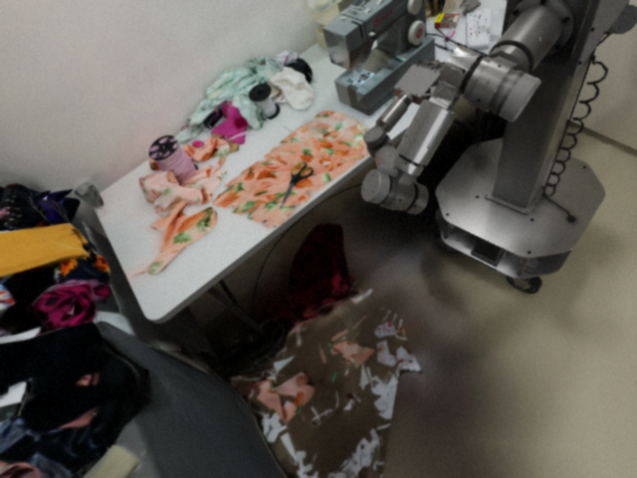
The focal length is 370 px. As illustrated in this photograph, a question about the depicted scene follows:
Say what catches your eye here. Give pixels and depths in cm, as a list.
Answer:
- pink spool (166, 150): 134.9 cm
- magenta cloth (238, 120): 150.8 cm
- peach pineapple print fabric (345, 141): 134.8 cm
- mint green printed cloth (224, 88): 154.5 cm
- white spool (264, 90): 146.0 cm
- white crumpled cloth (287, 87): 153.2 cm

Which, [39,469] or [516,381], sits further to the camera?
[516,381]

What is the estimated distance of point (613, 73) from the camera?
1715 mm

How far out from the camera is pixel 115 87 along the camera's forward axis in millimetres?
1362

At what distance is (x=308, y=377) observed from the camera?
1.729 m

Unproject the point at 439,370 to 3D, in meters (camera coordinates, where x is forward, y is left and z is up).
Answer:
(1.605, -0.518, -0.565)

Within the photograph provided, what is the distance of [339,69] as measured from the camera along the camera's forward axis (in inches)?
62.55

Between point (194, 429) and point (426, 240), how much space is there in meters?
1.364

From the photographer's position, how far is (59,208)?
1.326 metres

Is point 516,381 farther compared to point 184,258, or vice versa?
point 516,381

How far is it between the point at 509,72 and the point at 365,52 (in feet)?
2.234

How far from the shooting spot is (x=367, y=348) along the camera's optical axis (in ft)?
5.672

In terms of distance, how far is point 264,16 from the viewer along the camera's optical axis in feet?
5.008

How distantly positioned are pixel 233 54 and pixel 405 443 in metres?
1.727

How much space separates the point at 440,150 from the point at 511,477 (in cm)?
163.3

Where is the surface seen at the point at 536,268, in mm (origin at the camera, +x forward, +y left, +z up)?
(1492, -869, -117)

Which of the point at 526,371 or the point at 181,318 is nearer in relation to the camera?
the point at 526,371

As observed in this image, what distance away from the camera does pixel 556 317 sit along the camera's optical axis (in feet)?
5.247
